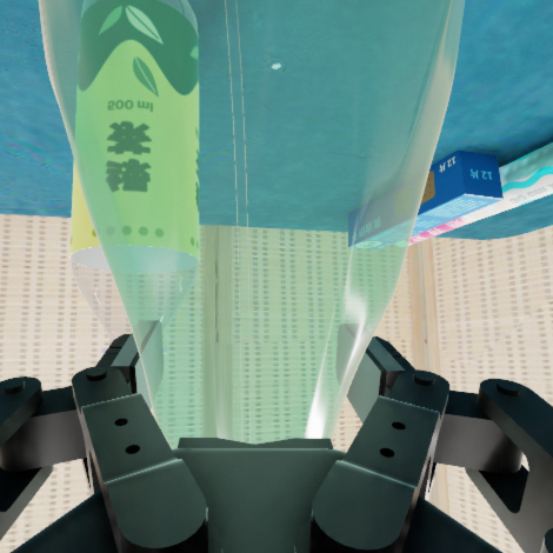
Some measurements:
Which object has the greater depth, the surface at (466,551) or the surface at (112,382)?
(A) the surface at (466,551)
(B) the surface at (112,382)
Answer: (B) the surface at (112,382)
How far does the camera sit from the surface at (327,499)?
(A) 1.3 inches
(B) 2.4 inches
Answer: (B) 2.4 inches
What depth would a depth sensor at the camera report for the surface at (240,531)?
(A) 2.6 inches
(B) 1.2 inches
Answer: (A) 2.6 inches
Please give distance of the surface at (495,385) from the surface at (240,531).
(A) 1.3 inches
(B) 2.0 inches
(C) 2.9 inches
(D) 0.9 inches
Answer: (C) 2.9 inches
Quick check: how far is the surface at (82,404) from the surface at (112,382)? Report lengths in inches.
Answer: 0.4 inches
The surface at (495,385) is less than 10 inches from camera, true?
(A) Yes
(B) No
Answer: (A) Yes
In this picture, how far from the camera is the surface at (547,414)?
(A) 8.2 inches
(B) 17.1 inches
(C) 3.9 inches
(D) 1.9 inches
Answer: (C) 3.9 inches
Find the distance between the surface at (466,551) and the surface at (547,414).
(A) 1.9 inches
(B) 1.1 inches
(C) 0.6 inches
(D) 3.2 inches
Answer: (A) 1.9 inches
